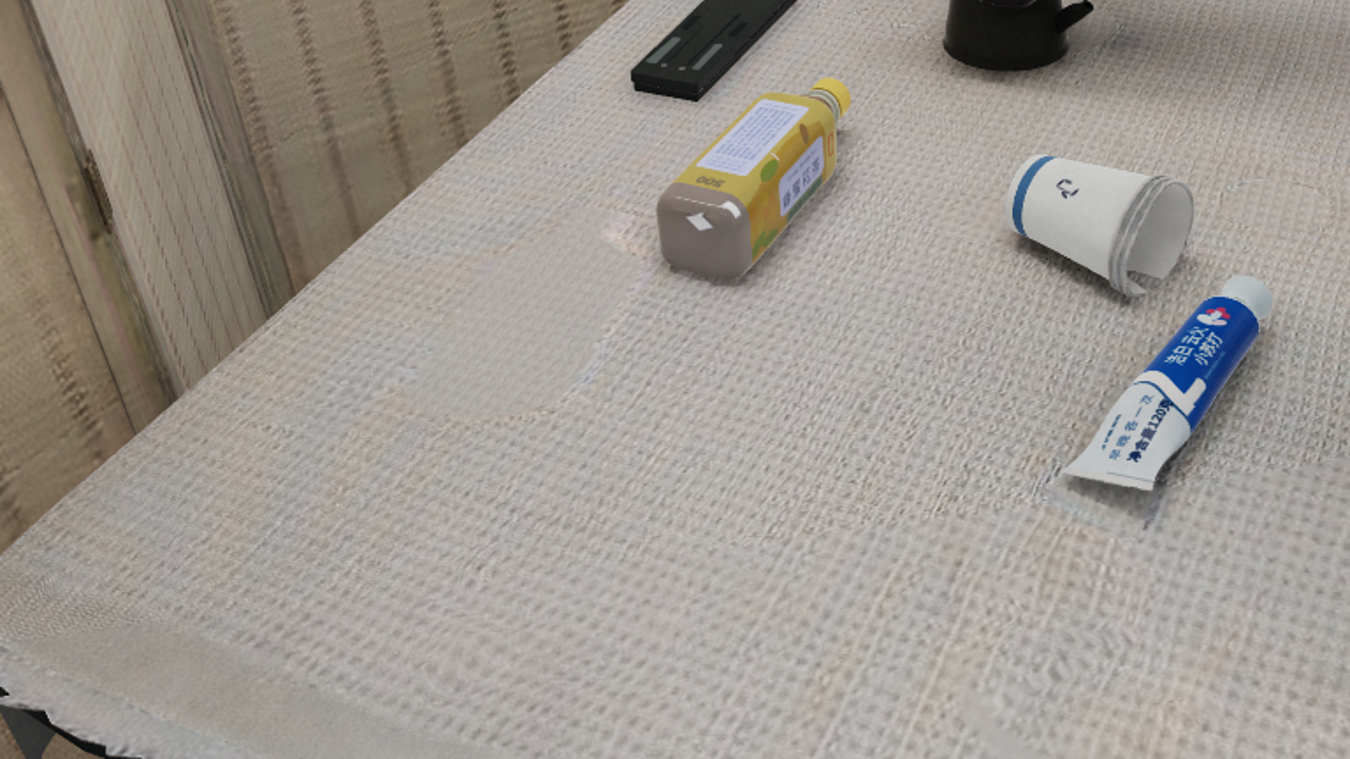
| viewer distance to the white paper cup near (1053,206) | 952 millimeters |
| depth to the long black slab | 1184 millimeters |
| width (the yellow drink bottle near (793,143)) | 75 millimeters |
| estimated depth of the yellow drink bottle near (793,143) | 1016 millimeters |
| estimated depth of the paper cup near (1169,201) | 955 millimeters |
